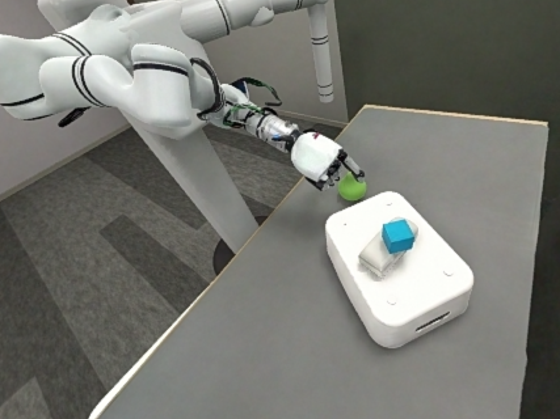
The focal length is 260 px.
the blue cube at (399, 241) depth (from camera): 38.3 cm
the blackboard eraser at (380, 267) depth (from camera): 40.5 cm
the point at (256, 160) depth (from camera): 237.8 cm
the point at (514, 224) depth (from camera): 48.4 cm
